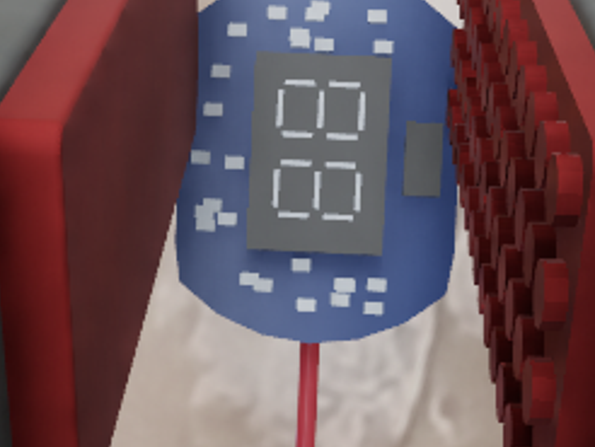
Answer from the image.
How far off is the spot at x=257, y=283 from whoever took this picture? Use a full sentence.
Relative to the camera, the spot at x=257, y=283 sits at a depth of 111 mm.
If I'm looking through this camera, how far away is the spot at x=291, y=90? Use a full sentence.
The spot at x=291, y=90 appears at a camera distance of 110 mm.
Camera distance of the spot at x=448, y=73? Use a full sentence.
In this image, the depth of the spot at x=448, y=73 is roughly 111 mm.
The spot at x=448, y=73 is how far from the spot at x=182, y=93? Use a full sentence.
The spot at x=182, y=93 and the spot at x=448, y=73 sit about 24 mm from each other.
What distance is the spot at x=322, y=97 from the camera at? Use a full sentence.
The distance between the camera and the spot at x=322, y=97 comes out to 109 mm.
